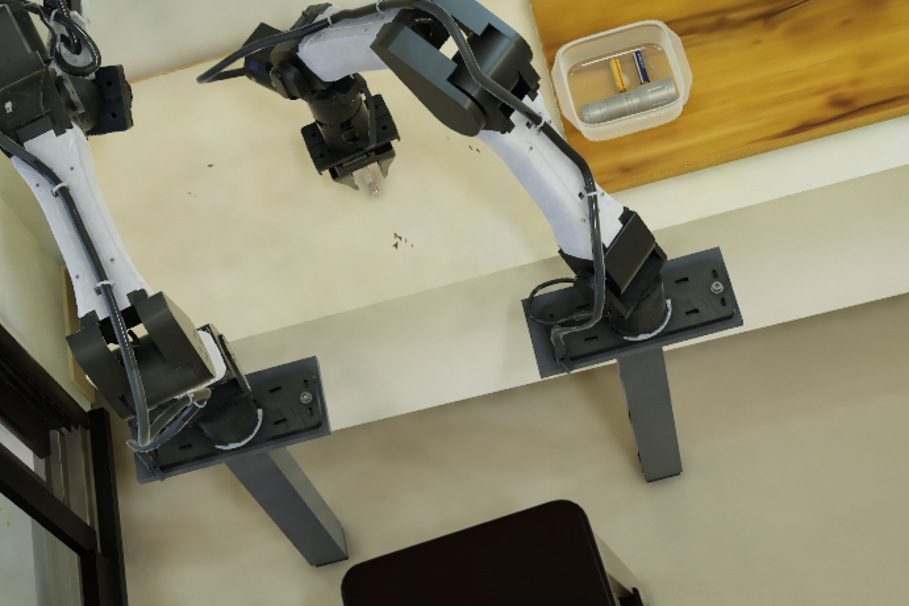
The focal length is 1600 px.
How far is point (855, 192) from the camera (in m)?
1.786
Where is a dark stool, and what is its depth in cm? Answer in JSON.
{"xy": [525, 597], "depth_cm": 163.9}
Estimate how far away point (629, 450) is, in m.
2.149
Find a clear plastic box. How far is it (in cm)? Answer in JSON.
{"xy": [591, 79], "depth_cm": 185.8}
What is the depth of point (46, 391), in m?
2.194
